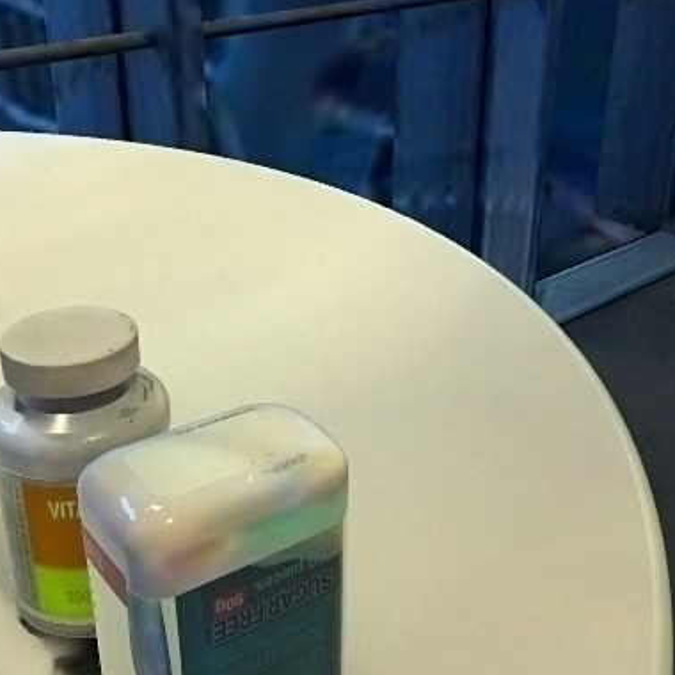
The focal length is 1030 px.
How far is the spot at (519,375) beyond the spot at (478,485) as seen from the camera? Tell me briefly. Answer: By about 78 mm.
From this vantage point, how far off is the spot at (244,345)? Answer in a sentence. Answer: I'd say 506 mm.
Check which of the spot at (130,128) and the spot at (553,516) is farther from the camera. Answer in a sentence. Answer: It's the spot at (130,128).
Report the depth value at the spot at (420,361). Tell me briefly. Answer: 491 mm.
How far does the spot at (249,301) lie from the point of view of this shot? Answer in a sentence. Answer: It's roughly 552 mm from the lens.
